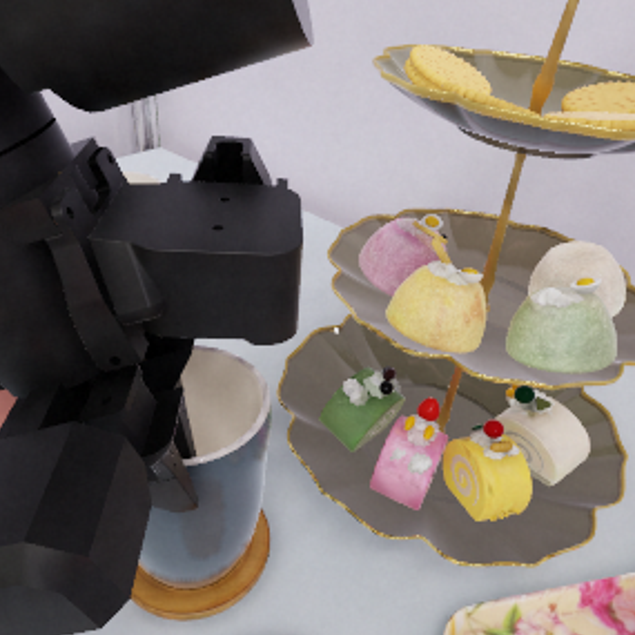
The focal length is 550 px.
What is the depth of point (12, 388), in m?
0.165
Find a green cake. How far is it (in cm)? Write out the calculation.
Pixel: (375, 411)
Edge pixels: (334, 434), (396, 372)
Apparent size = √((396 - 334)² + (434 - 372)²) = 88 px
Actual size ≈ 6.2 cm
Distance = focal length · actual size / apparent size = 550 · 6.2 / 88 = 38.8 cm
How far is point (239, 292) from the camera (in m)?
0.151
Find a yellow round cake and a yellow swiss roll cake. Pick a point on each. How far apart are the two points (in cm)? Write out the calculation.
Yellow round cake: pixel (431, 313), depth ≈ 28.8 cm
Yellow swiss roll cake: pixel (482, 489), depth ≈ 34.0 cm
Offset in the image plane ≈ 11.5 cm
Depth offset = 34.0 - 28.8 = 5.2 cm
Straight-line distance = √(offset in the image plane² + depth offset²) = √(11.5² + 5.2²) = 12.6 cm
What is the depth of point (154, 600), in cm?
29.9
